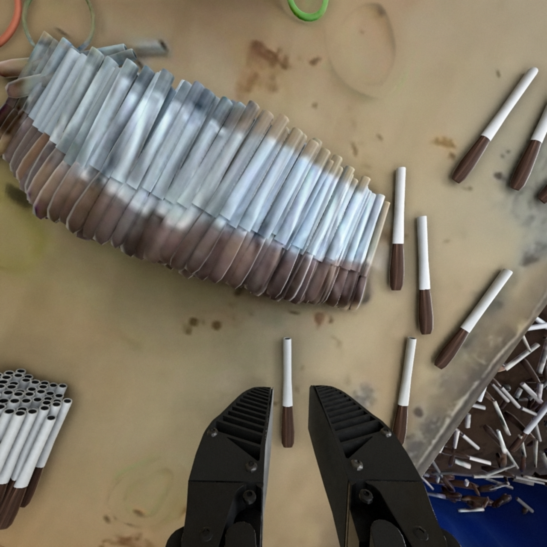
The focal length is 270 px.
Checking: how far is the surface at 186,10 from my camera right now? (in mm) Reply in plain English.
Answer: The surface at 186,10 appears at a camera distance of 139 mm.
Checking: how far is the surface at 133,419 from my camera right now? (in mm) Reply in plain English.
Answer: The surface at 133,419 appears at a camera distance of 160 mm.
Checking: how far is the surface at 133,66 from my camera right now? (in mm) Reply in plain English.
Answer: The surface at 133,66 appears at a camera distance of 96 mm.
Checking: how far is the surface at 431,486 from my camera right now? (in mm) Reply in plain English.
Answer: The surface at 431,486 appears at a camera distance of 333 mm.
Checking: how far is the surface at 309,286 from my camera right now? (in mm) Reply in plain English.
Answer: The surface at 309,286 appears at a camera distance of 133 mm.
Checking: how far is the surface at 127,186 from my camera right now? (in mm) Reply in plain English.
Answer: The surface at 127,186 appears at a camera distance of 98 mm.
